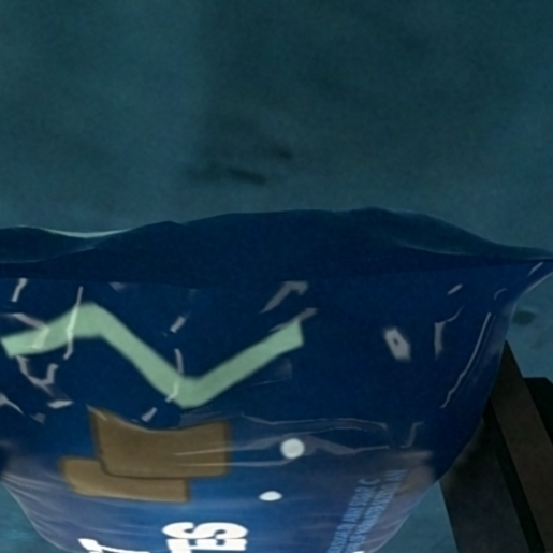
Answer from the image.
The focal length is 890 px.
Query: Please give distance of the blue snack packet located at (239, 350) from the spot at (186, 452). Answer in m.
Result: approx. 0.018 m
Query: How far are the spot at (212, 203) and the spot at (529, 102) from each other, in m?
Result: approx. 0.080 m
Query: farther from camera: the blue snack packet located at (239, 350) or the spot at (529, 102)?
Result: the spot at (529, 102)
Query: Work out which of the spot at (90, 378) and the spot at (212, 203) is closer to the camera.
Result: the spot at (90, 378)
